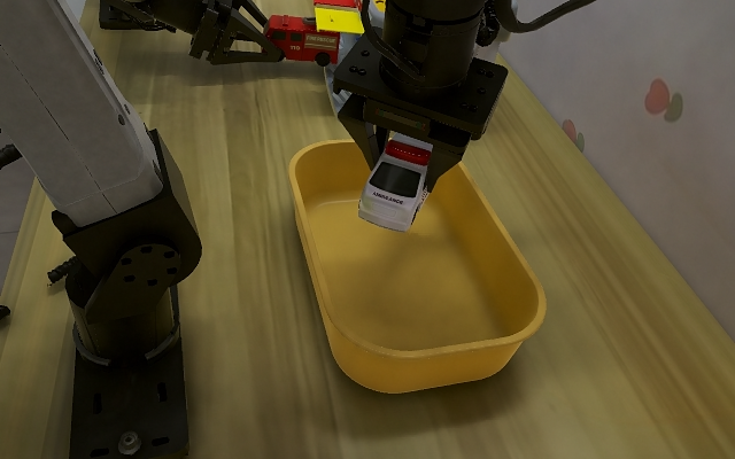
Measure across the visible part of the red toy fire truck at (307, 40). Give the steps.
Actual span ≈ 8.8 cm
Opposite edges: (265, 36), (338, 44)
Span in the image = √((338 − 265)² + (44 − 36)²) = 73 px
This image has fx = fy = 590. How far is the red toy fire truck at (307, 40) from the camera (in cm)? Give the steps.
Distance = focal length × actual span / span in the image = 590 × 8.8 / 73 = 71.1 cm
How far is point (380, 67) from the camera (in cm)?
37.7
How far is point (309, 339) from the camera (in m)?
0.46
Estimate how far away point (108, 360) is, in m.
0.40
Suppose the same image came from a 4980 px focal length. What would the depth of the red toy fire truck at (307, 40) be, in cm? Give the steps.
Distance = focal length × actual span / span in the image = 4980 × 8.8 / 73 = 600.3 cm
